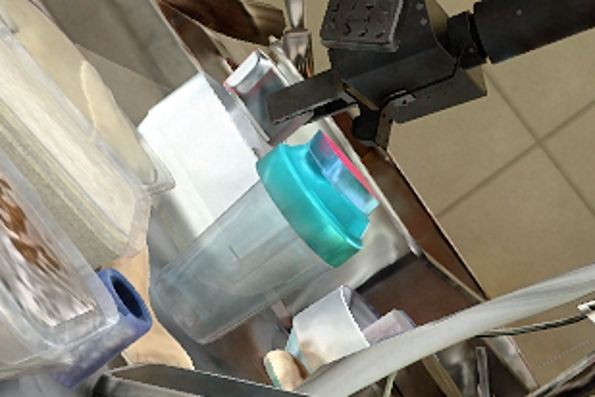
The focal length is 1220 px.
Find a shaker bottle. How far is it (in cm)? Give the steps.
Position in the image: (312, 191)
Opposite edges: (171, 315), (356, 167)
Apparent span = √((356 - 171)² + (315 - 167)²) = 237 px
Actual span ≈ 16.3 cm
Distance from the camera = focal length × actual span / apparent span = 1220 × 16.3 / 237 = 83.9 cm
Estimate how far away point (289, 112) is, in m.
0.967
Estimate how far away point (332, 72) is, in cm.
92.8
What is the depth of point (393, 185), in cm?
135.5
